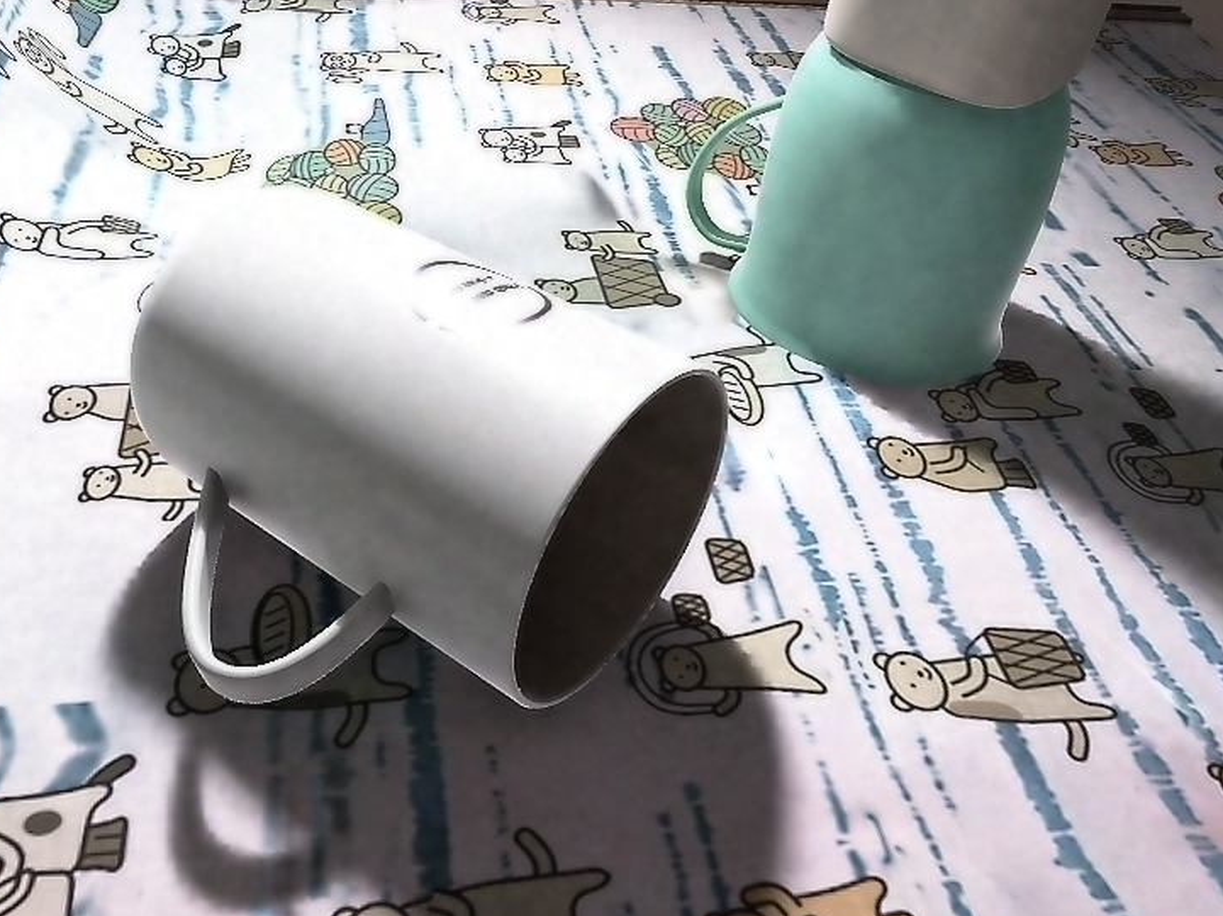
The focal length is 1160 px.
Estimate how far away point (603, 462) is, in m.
0.284
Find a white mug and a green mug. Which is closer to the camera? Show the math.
White mug: pixel (479, 463), depth ≈ 21.2 cm
Green mug: pixel (918, 204), depth ≈ 31.9 cm
Comparison: 21.2 < 31.9
Closer to the camera: white mug
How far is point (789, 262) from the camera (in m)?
0.352
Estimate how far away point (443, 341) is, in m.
0.224
